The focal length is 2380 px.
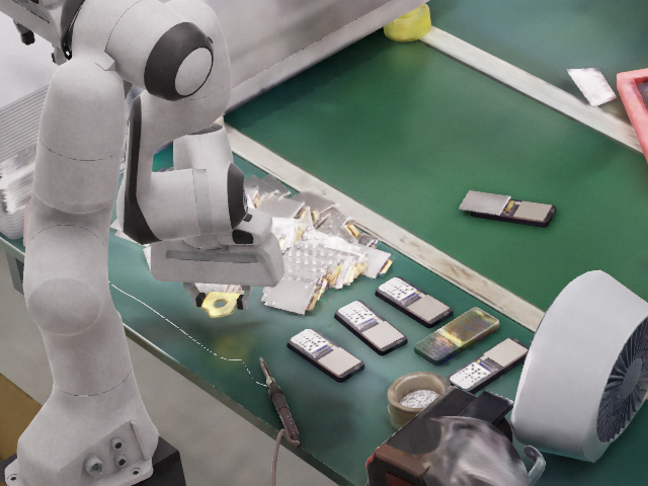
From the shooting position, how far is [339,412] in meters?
3.39

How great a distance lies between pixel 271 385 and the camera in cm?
343.0

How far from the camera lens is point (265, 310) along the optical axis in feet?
11.83

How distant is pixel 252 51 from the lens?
397.9cm

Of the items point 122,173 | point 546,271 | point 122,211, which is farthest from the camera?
point 122,173

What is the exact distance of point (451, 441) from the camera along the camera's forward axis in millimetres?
3141

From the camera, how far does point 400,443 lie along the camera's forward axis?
3167 mm

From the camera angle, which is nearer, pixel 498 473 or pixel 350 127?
pixel 498 473

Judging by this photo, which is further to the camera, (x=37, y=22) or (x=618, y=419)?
(x=37, y=22)

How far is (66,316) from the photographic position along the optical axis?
307.6 centimetres

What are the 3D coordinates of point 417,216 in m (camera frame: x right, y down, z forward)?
(0.148, -0.042, 3.767)

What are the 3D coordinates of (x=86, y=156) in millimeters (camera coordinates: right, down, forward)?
(-302, -110, 3025)

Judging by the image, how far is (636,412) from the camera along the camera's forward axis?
3.27 m

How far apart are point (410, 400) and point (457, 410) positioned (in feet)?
0.51

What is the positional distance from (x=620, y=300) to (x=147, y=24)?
28.66 inches

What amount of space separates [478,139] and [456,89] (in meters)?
0.16

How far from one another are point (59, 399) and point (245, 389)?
30.7 cm
